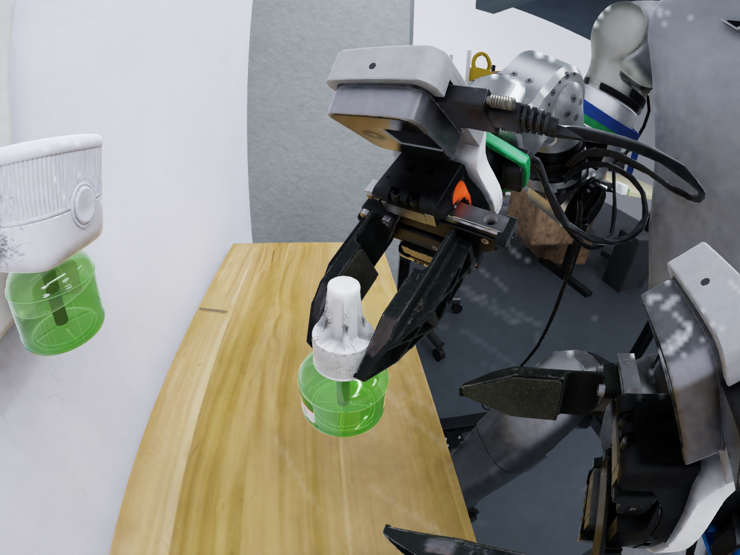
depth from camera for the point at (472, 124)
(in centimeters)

About 10.6 cm.

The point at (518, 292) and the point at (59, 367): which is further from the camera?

The point at (518, 292).

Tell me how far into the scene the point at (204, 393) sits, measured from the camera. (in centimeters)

About 29.4 cm.

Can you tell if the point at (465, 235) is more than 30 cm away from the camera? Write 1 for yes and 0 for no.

0

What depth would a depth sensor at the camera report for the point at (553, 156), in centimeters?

About 21.2 cm.

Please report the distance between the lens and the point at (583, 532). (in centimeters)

About 8.4 cm.

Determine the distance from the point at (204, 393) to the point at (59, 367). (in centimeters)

About 16.6 cm.

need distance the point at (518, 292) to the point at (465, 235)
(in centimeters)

About 184.5 cm.

